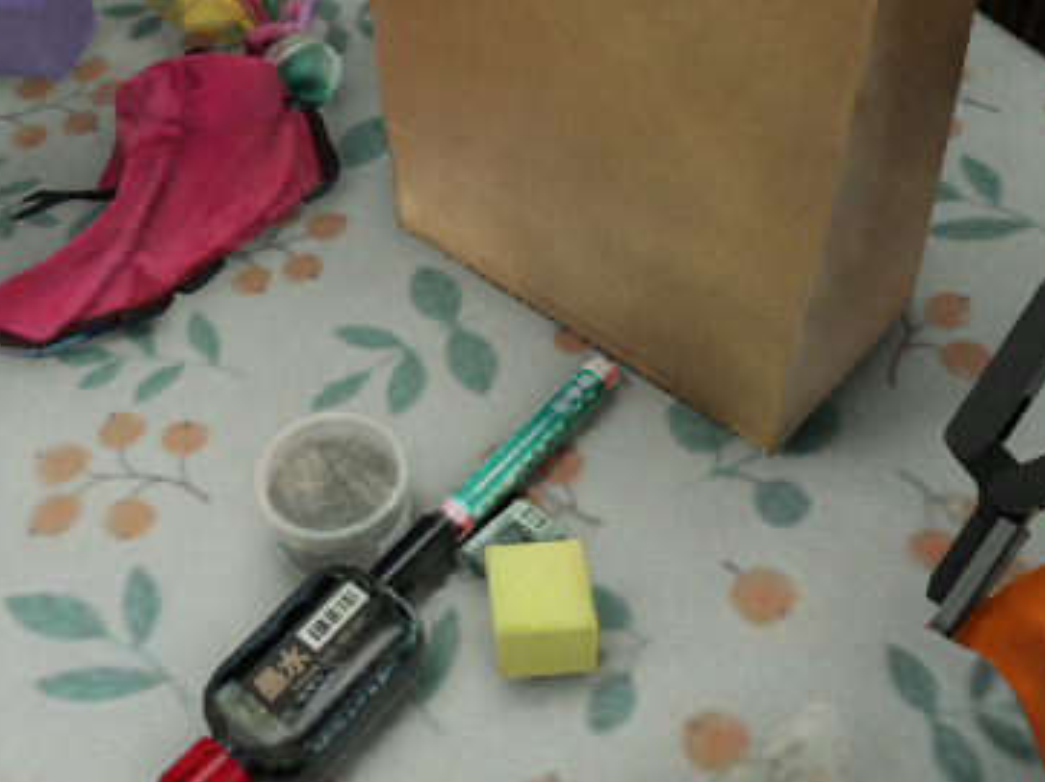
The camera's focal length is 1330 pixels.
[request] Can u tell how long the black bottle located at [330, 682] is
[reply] 3.1 inches
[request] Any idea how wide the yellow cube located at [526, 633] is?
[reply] 1.4 inches
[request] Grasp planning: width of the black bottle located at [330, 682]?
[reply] 2.0 inches
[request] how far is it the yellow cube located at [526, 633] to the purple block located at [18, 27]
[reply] 17.5 inches
